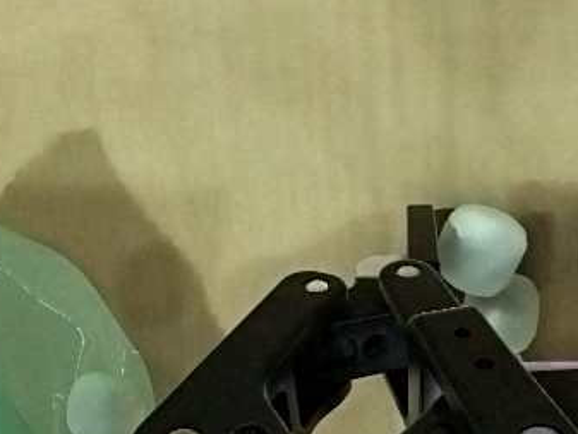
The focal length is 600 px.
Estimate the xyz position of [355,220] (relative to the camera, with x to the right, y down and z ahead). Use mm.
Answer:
(20, 1, 182)

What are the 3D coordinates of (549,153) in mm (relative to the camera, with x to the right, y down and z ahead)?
(76, -18, 164)

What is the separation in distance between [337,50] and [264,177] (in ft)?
0.144

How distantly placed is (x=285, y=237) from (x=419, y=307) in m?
0.085

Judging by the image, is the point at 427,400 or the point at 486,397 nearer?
the point at 486,397

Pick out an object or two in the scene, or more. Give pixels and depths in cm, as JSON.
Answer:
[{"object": "marshmallow", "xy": [481, 235], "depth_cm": 15.5}]

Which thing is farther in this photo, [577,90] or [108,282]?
[108,282]

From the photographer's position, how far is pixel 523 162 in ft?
0.547

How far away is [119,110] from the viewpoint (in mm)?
181

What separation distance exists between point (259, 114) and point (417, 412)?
101 mm

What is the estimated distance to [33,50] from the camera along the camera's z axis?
0.177 m

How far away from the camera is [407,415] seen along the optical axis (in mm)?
113

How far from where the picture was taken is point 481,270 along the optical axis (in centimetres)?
15.7

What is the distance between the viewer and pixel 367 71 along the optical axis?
0.164 m

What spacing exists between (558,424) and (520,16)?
0.119 m

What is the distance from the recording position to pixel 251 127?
17.6 centimetres

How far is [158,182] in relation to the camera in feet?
0.617

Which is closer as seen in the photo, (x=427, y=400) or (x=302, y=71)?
(x=427, y=400)
